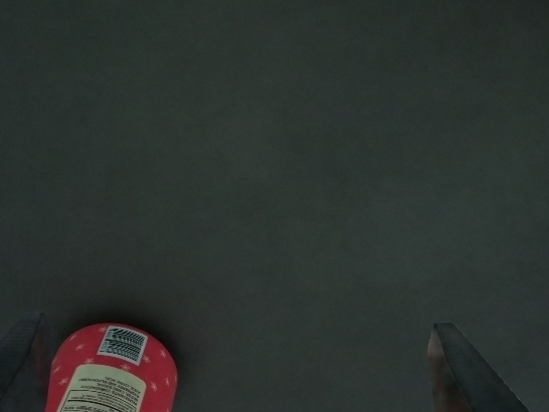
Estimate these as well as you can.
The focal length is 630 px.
Input: In this photo, does the spot at pixel (x=252, y=295) lie less than 55 centimetres from the point the shot was taken from?
Output: yes
Input: Does the spot at pixel (x=327, y=30) or the spot at pixel (x=158, y=350) sit farther from the camera?
Output: the spot at pixel (x=158, y=350)
Input: Find the distance between the spot at pixel (x=536, y=218) and the camera. Measure in centimeters.
Output: 30.2 centimetres
Input: The spot at pixel (x=94, y=114) — depth in centimeters?
Output: 28.3 centimetres
